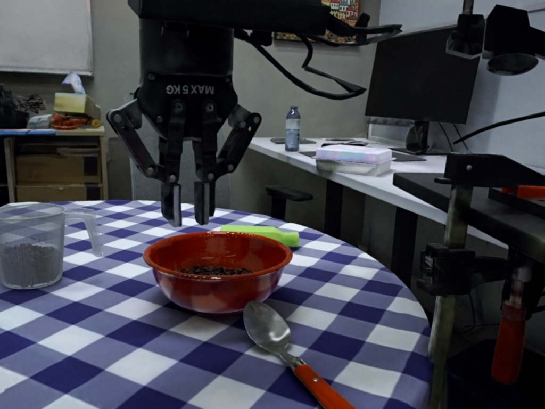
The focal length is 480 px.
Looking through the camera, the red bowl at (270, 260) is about 1.9 feet away.
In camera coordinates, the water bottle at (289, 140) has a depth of 6.3 feet.
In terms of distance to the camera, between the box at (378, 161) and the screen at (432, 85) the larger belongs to the screen.
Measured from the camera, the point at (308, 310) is 1.7 feet away.
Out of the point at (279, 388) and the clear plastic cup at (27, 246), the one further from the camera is the clear plastic cup at (27, 246).
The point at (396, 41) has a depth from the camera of 7.0 feet.
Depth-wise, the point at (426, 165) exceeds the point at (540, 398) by 1.9 feet.
